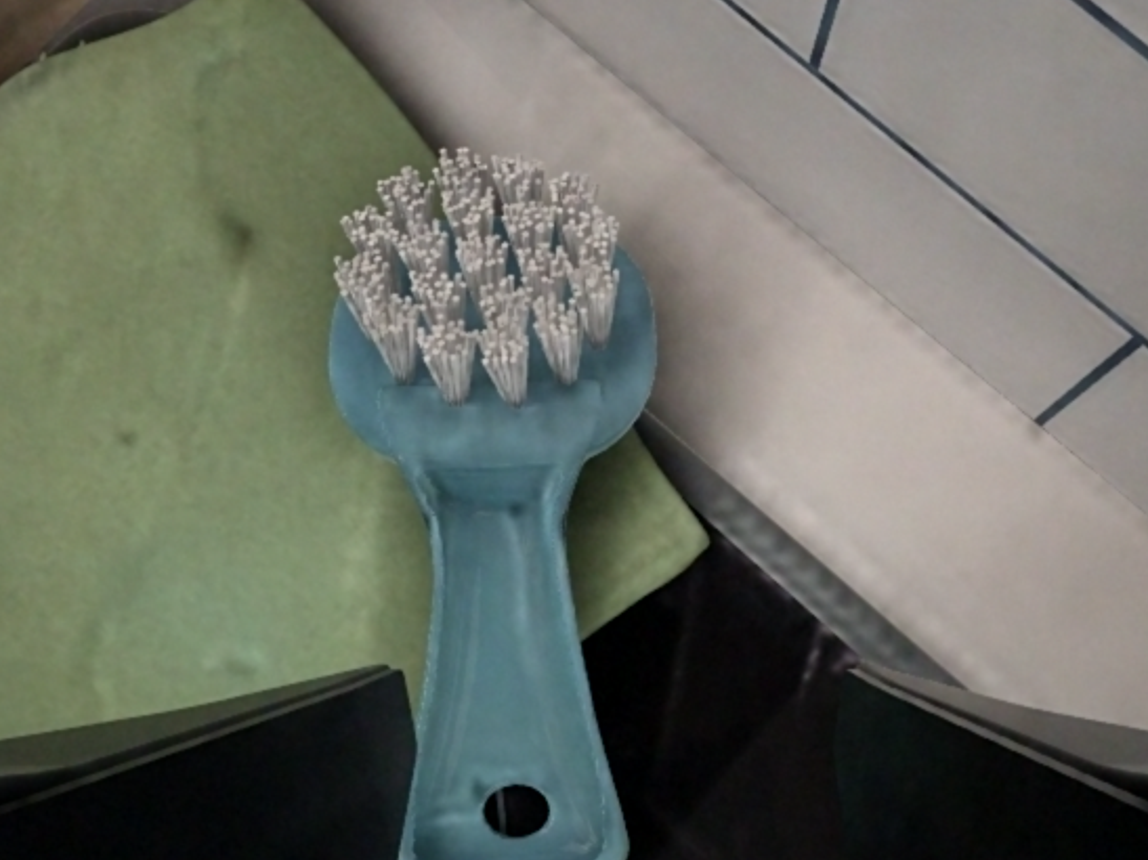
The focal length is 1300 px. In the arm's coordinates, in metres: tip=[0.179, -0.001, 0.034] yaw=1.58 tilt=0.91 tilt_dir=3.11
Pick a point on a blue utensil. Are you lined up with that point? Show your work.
Blue utensil: at (458, 334)
Where the gripper would land if lowered vertically: (618, 727)
Gap right in the image ≈ -0.019 m
Gap up in the image ≈ 0.042 m
Image right, in the arm's axes = (cos(yaw), sin(yaw)) = (cos(1.58), sin(1.58)) = (-0.009, 1.000)
Image up, in the arm's axes = (-sin(yaw), cos(yaw)) = (-1.000, -0.009)
Move = gap right × image right + gap up × image up = -0.019 × (-0.009, 1.000) + 0.042 × (-1.000, -0.009) = (-0.042, -0.019) m
New position = tip + move = (0.179, -0.001) + (-0.042, -0.019) = (0.137, -0.020) m
Distance to move = √((-0.042)² + (-0.019)²) = 0.046 m
Lined up (within 0.02 m)? 0.046 ≥ 0.02, so no
